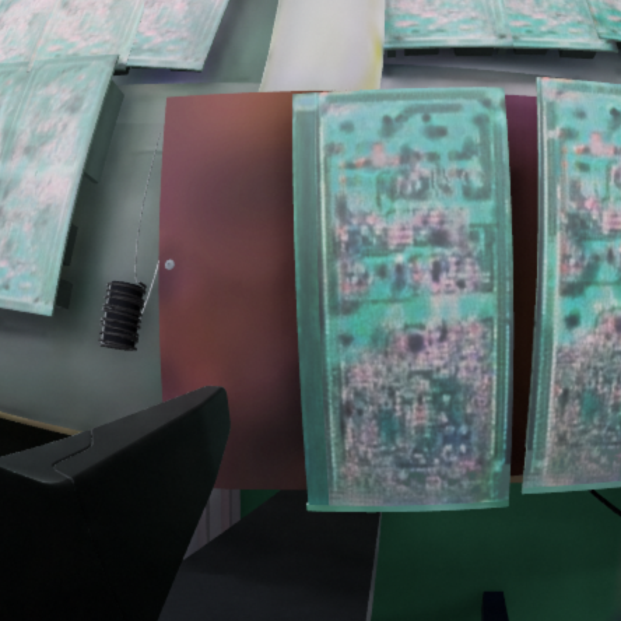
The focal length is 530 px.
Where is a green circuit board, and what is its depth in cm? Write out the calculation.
Pixel: (367, 350)
Edges: (296, 303), (512, 296)
Span in pixels = sqrt((512 - 296)^2 + (303 - 296)^2) = 216 px
Real span ≈ 7.0 cm
Depth = focal length * real span / span in pixels = 530 * 7.0 / 216 = 17.2 cm
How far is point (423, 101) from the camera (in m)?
0.168
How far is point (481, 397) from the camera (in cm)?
16.8
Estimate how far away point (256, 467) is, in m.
0.194
